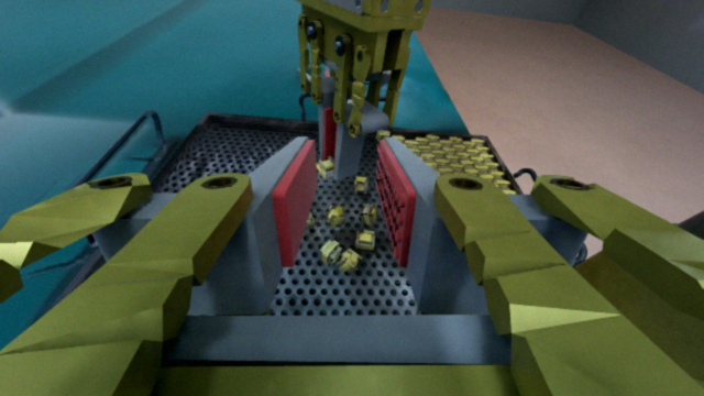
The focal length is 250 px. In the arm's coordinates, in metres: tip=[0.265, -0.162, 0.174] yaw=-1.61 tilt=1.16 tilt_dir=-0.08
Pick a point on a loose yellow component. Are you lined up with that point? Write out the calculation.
Loose yellow component: pixel (327, 250)
Going straight down, the gripper lands at: (331, 288)
Error right in the picture ~ -0.006 m
Error up in the picture ~ 0.029 m
Picture right, in the arm's axes = (cos(yaw), sin(yaw)) = (cos(-1.61), sin(-1.61)) = (-0.039, -0.999)
Picture up, in the arm's axes = (-sin(yaw), cos(yaw)) = (0.999, -0.039)
Move = error right * picture right + error up * picture up = -0.006 * (-0.039, -0.999) + 0.029 * (0.999, -0.039) = (0.029, 0.005) m
Target = tip + move = (0.265, -0.162) + (0.029, 0.005) = (0.294, -0.157) m
Distance to move = sqrt(0.029**2 + 0.005**2) = 0.029 m
Lined up (within 0.02 m)? 0.029 >= 0.02, so no
